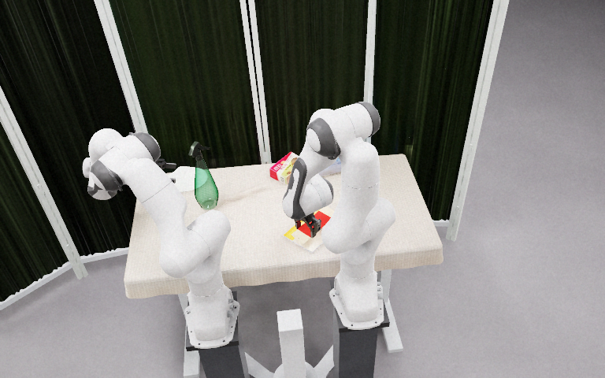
Prompt: Which sits in front relative to the camera, the clear green spray bottle at (202, 177) or the point at (333, 129)?
Response: the point at (333, 129)

Prompt: Need to know the nearer one: the point at (140, 224) or the point at (371, 317).
Response: the point at (371, 317)

Prompt: If I drew a straight line from the point at (140, 224) to the clear green spray bottle at (202, 177), how long would it be?
Response: 33 cm

